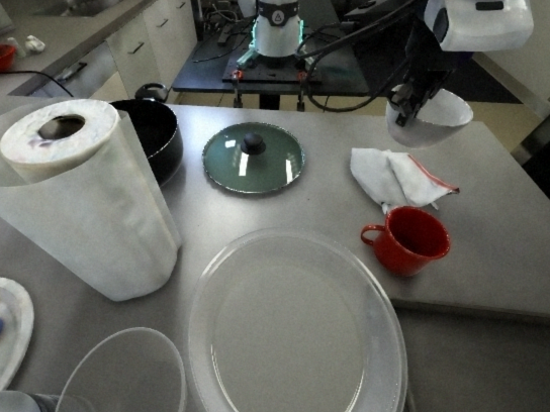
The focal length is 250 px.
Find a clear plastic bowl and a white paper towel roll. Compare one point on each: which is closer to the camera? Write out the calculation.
Clear plastic bowl: pixel (287, 302), depth ≈ 37.9 cm
White paper towel roll: pixel (106, 234), depth ≈ 27.8 cm
Depths: 27.8 < 37.9
Closer to the camera: white paper towel roll
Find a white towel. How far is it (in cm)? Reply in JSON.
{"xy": [399, 178], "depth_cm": 53.2}
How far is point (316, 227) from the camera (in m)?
0.489
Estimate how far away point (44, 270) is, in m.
0.436
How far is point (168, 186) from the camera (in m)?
0.562
